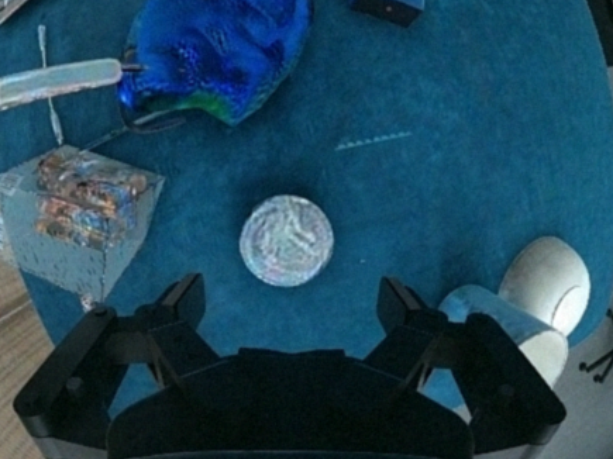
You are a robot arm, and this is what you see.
20 centimeters — is the white bar located at [90, 72] closer than that to the camera? True or false?
=> true
distance camera the point at [495, 61]
=> 21.0 centimeters
what's the real distance the point at [522, 413] to the white bar located at [90, 72]
=> 21.2 centimeters
I need to know: is the point at [605, 258] nearer the camera than the point at [138, 16] is? True or false?
=> false
Work out which of the point at [44, 4] and the point at [522, 413] is closer to the camera.
=> the point at [522, 413]
Next, the distance between the point at [495, 61] and the point at [44, 4].
=> 43.6 centimeters
Given the point at [302, 368] and the point at [558, 179], return the one closer to the camera.
=> the point at [302, 368]
Straight-line distance, the point at [138, 16] to the point at [558, 179]?
=> 39.2 centimeters
